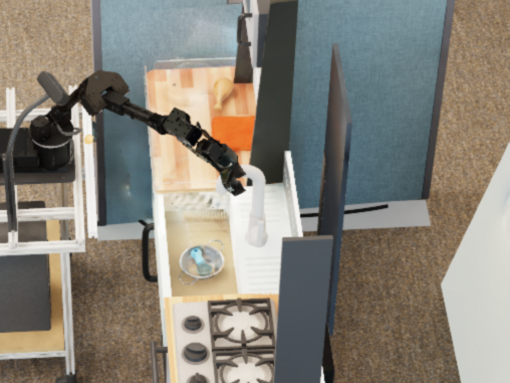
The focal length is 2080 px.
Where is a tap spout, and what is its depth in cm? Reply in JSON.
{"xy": [259, 180], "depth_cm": 436.1}
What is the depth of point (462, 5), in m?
5.836
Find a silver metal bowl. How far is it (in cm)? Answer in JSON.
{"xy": [216, 257], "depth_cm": 459.0}
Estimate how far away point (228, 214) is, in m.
4.673
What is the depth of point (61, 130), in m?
4.562
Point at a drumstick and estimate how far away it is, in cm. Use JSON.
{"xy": [220, 86], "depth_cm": 479.7}
